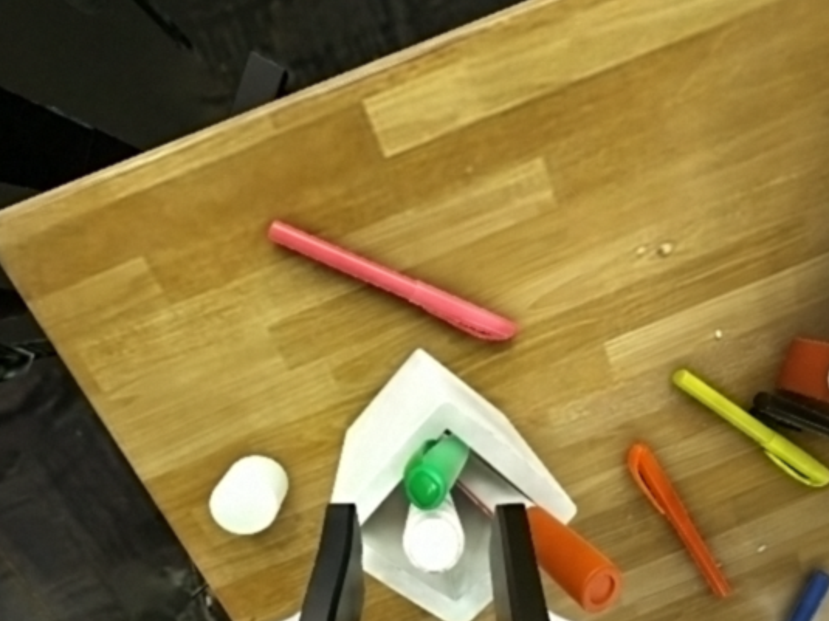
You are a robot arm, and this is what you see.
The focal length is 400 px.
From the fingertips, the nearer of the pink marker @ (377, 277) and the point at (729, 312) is the pink marker @ (377, 277).
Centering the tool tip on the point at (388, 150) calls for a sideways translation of 0.02 meters to the left.
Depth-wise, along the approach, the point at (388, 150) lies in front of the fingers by 0.17 meters.
